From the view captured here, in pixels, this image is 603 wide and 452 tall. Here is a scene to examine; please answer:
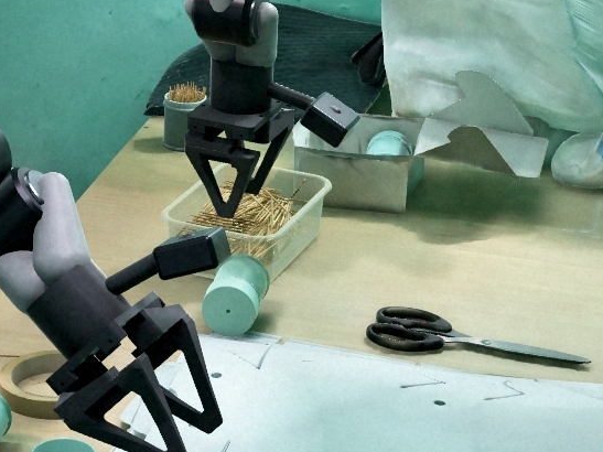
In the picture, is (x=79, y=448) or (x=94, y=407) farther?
(x=79, y=448)

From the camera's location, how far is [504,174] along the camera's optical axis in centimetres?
201.5

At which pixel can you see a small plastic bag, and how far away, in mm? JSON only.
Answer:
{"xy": [591, 153], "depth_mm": 1965}

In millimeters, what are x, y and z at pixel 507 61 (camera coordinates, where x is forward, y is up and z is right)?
(1954, 172, 215)

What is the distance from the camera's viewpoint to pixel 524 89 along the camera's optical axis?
1960mm

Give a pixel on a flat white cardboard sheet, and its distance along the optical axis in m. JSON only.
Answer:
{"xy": [538, 431], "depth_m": 1.454}

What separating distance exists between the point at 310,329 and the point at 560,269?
28.4 centimetres

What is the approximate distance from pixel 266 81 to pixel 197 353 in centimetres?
43.4

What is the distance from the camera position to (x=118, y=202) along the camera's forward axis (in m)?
1.90

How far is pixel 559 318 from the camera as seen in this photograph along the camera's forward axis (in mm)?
1698

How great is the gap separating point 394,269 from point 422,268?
0.092 feet

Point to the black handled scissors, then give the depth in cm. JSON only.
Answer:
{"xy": [395, 324], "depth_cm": 164.7}

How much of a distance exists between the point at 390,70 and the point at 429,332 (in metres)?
0.50

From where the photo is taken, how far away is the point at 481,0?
193.1 centimetres

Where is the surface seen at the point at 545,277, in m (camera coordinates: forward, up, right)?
(1.778, -0.049, 0.232)

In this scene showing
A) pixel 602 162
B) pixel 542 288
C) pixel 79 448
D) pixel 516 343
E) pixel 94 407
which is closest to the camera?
pixel 94 407

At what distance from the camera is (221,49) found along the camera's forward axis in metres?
1.67

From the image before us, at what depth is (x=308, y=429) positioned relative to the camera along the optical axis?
4.770 feet

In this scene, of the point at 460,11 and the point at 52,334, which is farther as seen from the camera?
the point at 460,11

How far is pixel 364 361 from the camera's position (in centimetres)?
158.1
